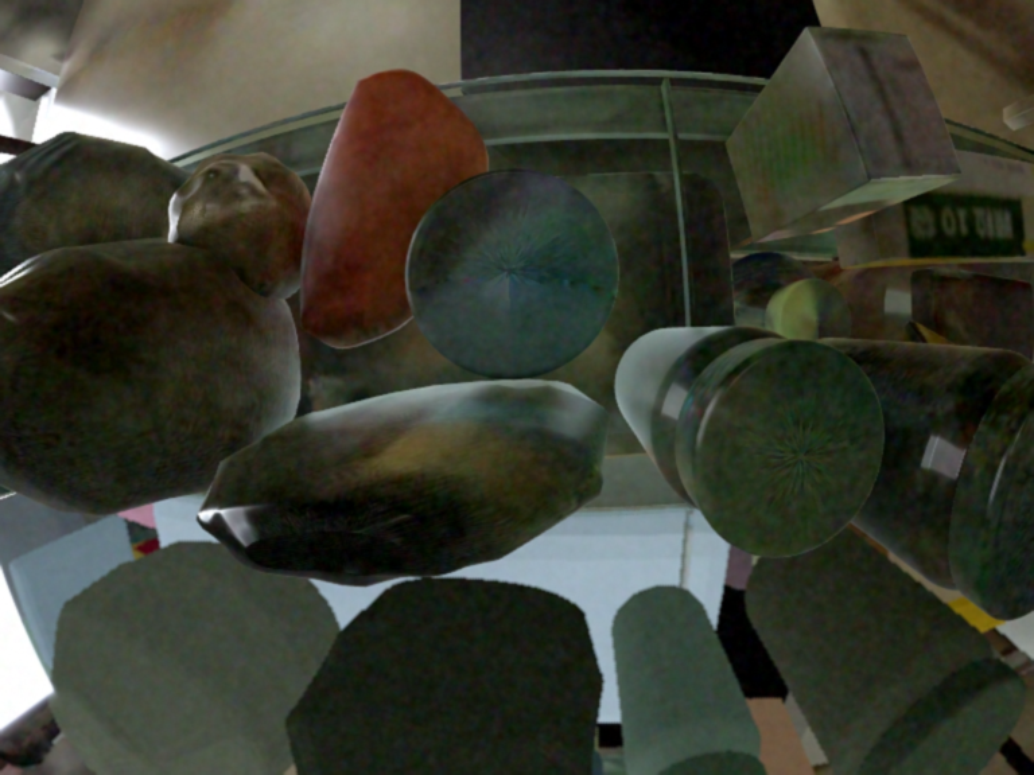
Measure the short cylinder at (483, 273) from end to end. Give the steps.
Physical span ≈ 4.7 cm
Edges: (405, 273), (618, 273)
Apparent span = 618 − 405 = 213 px
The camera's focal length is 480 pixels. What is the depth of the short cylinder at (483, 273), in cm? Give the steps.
Depth = focal length × physical span ÷ apparent span = 480 × 4.7 ÷ 213 = 10.6 cm
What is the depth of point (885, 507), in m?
0.084
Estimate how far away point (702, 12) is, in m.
0.547
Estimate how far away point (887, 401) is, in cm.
8.9
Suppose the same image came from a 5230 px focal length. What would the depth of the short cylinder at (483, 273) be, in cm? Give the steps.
Depth = focal length × physical span ÷ apparent span = 5230 × 4.7 ÷ 213 = 115.4 cm
